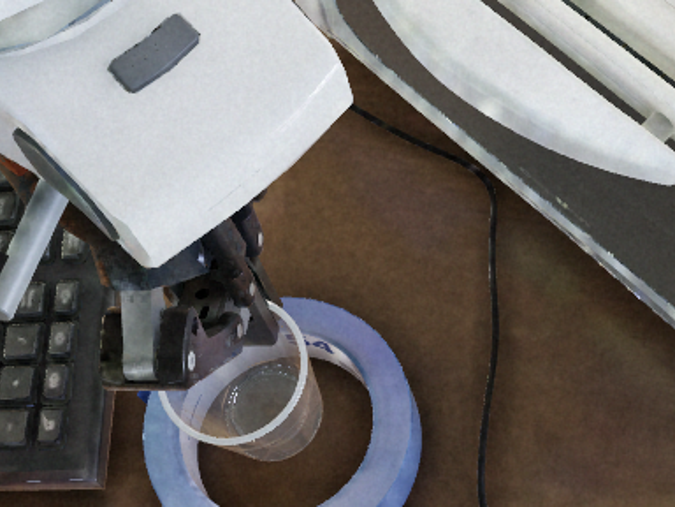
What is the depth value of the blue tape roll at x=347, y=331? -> 62.1 cm
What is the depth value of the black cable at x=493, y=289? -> 64.5 cm
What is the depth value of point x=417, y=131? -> 68.7 cm
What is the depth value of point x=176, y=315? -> 44.6 cm
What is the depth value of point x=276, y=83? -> 34.0 cm
